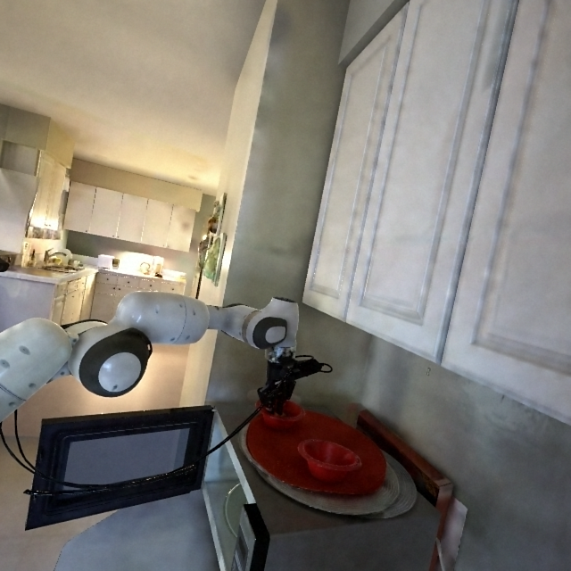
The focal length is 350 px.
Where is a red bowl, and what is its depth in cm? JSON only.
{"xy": [331, 454], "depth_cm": 87.8}
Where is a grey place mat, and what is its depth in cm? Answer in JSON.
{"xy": [331, 503], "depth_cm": 74.4}
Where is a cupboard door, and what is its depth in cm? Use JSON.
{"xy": [394, 267], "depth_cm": 72.4}
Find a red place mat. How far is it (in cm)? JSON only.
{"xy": [314, 414], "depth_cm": 116.2}
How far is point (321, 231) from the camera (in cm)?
115.5
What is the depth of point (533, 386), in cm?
42.1
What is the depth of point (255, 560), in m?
0.63
